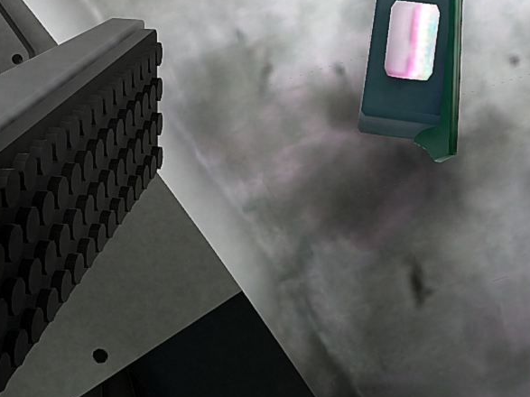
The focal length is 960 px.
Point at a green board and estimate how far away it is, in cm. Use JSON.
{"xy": [427, 69], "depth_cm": 14.8}
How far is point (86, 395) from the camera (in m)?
0.79
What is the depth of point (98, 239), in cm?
10.3
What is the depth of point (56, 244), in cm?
9.0
